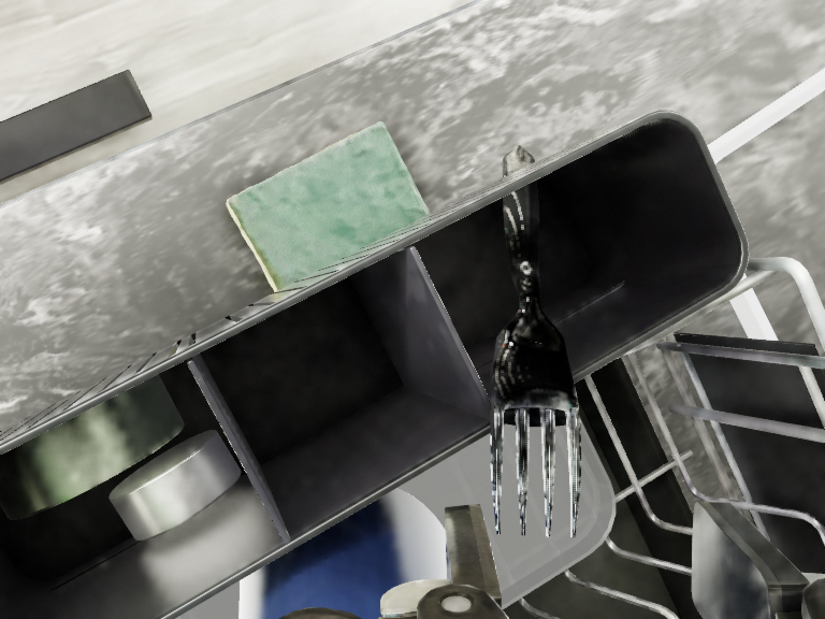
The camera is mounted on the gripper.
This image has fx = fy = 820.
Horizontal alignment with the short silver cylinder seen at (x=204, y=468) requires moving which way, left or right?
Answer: left
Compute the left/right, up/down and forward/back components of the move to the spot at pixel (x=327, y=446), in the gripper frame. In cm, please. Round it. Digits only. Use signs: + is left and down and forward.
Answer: [+7, +2, +13]
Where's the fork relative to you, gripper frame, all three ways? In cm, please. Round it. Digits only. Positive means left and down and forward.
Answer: [+0, -2, +8]
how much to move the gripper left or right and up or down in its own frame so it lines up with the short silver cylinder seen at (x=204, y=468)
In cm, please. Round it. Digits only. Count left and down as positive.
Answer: [+10, +2]
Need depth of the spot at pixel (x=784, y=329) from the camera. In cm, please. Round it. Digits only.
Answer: 45
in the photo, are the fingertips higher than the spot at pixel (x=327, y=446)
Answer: no
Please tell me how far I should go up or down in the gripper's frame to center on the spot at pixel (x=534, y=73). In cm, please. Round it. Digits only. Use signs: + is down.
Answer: -13
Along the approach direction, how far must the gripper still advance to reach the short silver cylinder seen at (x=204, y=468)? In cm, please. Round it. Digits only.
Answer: 11
